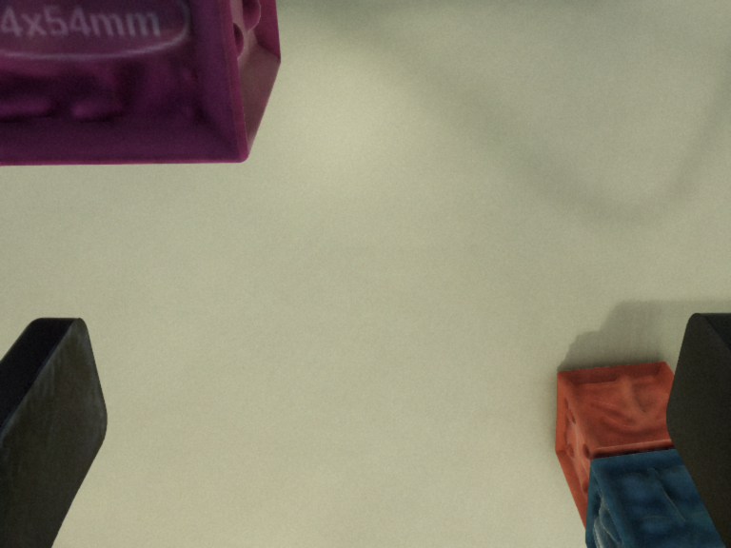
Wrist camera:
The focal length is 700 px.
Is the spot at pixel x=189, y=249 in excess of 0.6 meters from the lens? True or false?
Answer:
False
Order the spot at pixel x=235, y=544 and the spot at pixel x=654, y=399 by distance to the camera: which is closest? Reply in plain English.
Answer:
The spot at pixel x=654, y=399 is in front.
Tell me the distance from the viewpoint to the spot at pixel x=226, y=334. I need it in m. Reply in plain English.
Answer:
Around 0.331 meters.
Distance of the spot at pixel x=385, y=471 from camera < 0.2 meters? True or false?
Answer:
False
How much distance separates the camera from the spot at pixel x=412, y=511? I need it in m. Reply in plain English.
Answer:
Roughly 0.397 meters.
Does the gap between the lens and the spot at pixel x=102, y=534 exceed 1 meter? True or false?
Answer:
False
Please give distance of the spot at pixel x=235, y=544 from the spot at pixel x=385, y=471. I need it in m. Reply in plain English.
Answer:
roughly 0.103 meters
